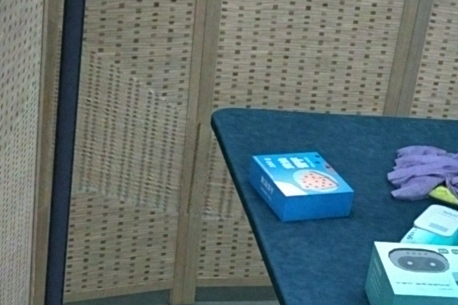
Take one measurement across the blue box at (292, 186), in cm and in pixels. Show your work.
True size ≈ 17.1 cm
Edges: (255, 189), (346, 183)
Apparent size = sqrt((346 - 255)^2 + (189 - 183)^2) = 91 px
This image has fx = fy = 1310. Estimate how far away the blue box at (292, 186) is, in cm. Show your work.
Distance = focal length * true size / apparent size = 1310 * 17.1 / 91 = 246.2 cm
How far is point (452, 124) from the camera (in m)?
2.89
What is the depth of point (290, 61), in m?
3.15
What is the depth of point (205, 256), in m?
3.38
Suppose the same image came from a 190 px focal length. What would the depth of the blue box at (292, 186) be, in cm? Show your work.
Distance = focal length * true size / apparent size = 190 * 17.1 / 91 = 35.7 cm
